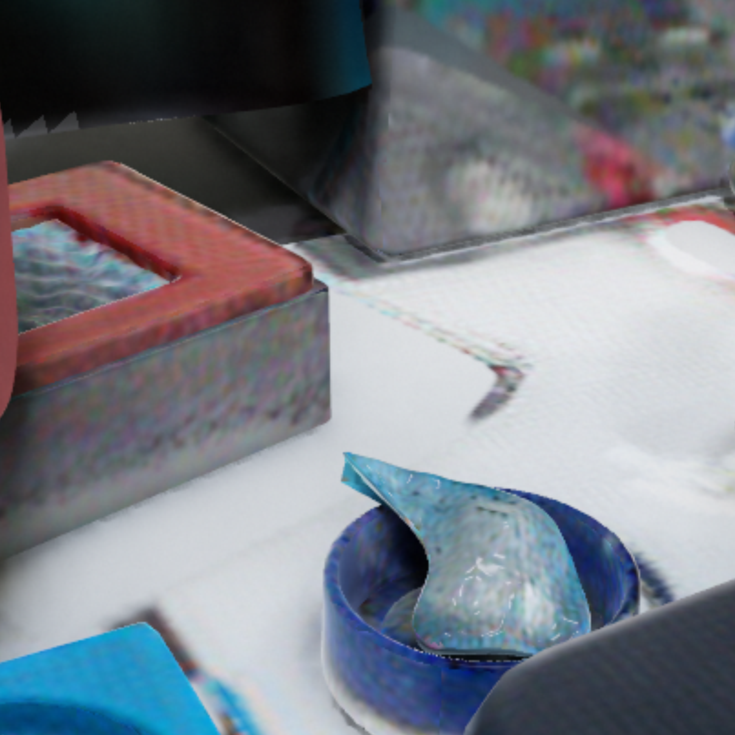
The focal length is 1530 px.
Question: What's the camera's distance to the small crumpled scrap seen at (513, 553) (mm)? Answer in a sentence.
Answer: The picture puts the small crumpled scrap seen at (513, 553) at a depth of 161 millimetres.

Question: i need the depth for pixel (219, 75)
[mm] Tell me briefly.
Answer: The depth of pixel (219, 75) is 245 millimetres.

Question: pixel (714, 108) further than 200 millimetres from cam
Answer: yes

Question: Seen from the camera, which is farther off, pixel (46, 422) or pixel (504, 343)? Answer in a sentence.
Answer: Depth comparison of pixel (46, 422) and pixel (504, 343): the farther is pixel (504, 343).

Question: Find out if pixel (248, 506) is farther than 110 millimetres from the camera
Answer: yes

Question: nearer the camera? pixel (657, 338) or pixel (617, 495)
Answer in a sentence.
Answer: Looking at pixel (657, 338) and pixel (617, 495), what sits nearer the lens is pixel (617, 495).

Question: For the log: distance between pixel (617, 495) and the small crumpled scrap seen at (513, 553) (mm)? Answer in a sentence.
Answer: Going straight from pixel (617, 495) to the small crumpled scrap seen at (513, 553) covers 43 millimetres.

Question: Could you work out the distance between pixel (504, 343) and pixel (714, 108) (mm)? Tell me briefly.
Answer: distance from pixel (504, 343) to pixel (714, 108) is roughly 80 millimetres

